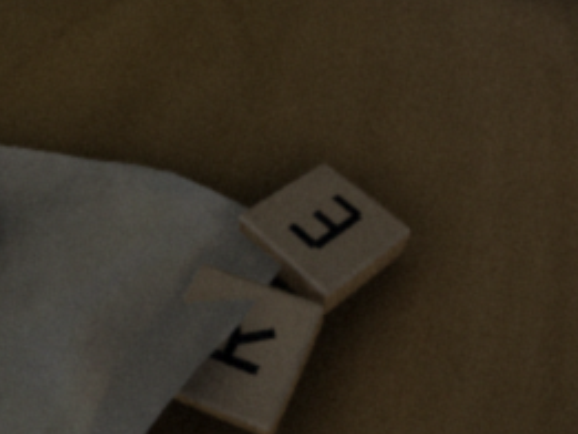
How far off is pixel column 317, row 21 from whoever took this picture?
1: 72 millimeters
2: 124 millimeters
-> 2: 124 millimeters
is pixel column 193, row 271 more distant from the lens than pixel column 550, row 145
1: Yes
2: No
-> 2: No
Pixel column 18, row 45 and pixel column 545, row 111: which is further from the camera?
1: pixel column 545, row 111
2: pixel column 18, row 45
-> 2: pixel column 18, row 45
Compute the depth of pixel column 384, row 200 in camera coordinates.
1: 54 millimeters
2: 93 millimeters
3: 32 millimeters
-> 2: 93 millimeters
What's the distance from my viewpoint to pixel column 271, row 102?
1: 157 millimeters
2: 108 millimeters
-> 2: 108 millimeters
